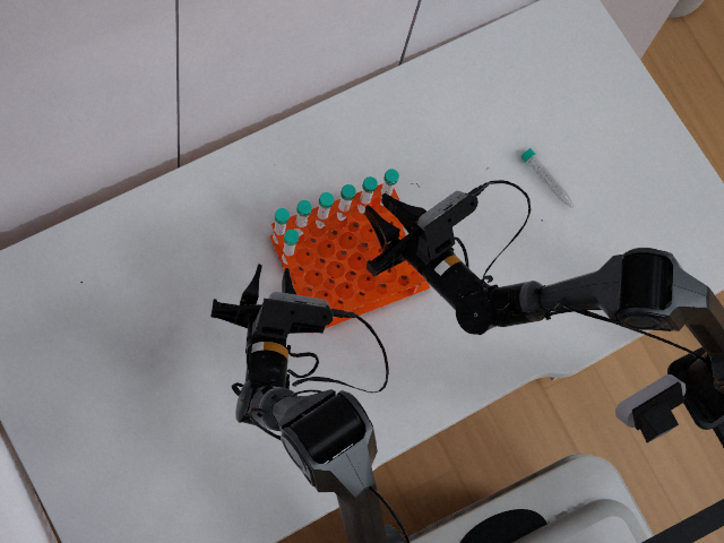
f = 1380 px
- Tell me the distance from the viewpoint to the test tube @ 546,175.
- About 2.26 meters from the camera.
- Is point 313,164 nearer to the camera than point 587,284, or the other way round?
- point 587,284
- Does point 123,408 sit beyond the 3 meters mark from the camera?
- no
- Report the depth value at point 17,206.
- Maybe 2.12 meters.
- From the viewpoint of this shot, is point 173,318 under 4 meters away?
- yes
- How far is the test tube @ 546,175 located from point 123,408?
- It comes to 0.77 meters.
